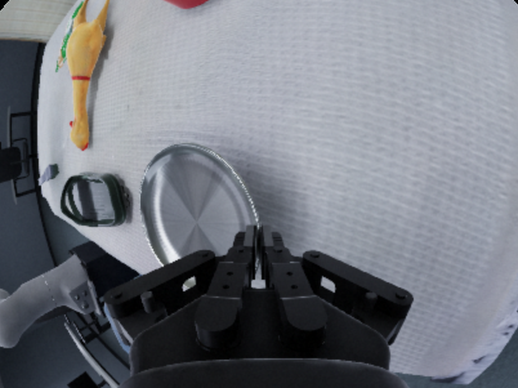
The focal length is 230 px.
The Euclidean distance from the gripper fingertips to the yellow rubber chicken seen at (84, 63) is 421 millimeters.
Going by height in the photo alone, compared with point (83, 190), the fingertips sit lower.
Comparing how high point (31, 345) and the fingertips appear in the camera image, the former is lower.
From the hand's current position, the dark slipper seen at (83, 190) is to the left.
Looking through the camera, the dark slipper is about 373 millimeters away.
